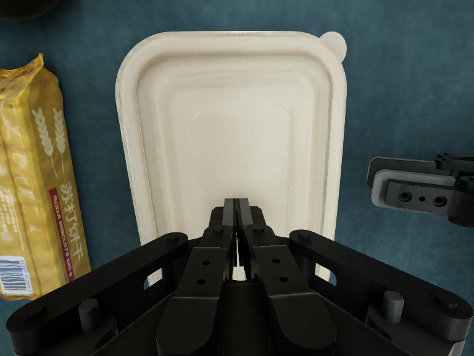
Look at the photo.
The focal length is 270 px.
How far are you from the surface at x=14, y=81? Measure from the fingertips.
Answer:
6.5 inches
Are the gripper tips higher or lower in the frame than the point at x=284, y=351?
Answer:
Higher
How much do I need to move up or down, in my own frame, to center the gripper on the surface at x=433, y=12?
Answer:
Up by 4.9 inches
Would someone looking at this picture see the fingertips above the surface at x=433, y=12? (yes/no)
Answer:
No
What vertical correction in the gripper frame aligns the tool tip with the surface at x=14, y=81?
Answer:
Up by 3.0 inches
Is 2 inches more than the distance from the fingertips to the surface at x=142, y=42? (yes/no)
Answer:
No
